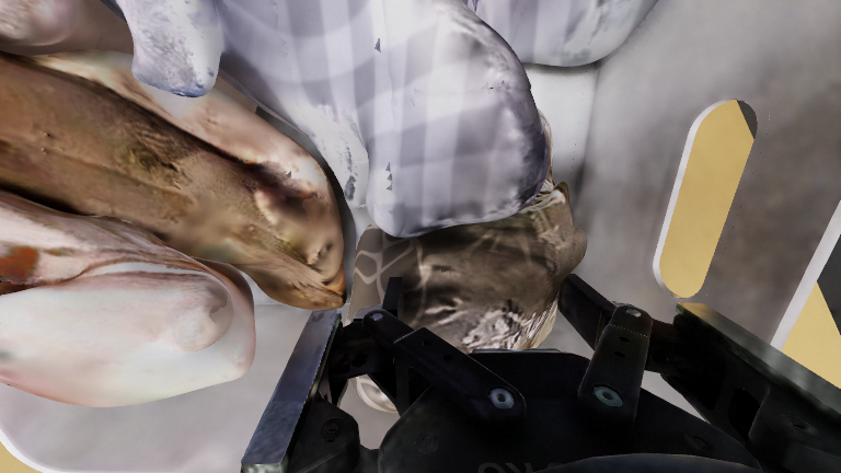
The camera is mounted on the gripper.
fingertip move to the surface at (199, 104):
left 16 centimeters; up 10 centimeters; forward 2 centimeters
the surface at (691, 263) left/right of gripper:
right
the surface at (346, 249) left-right offset relative to the gripper:
left 11 centimeters
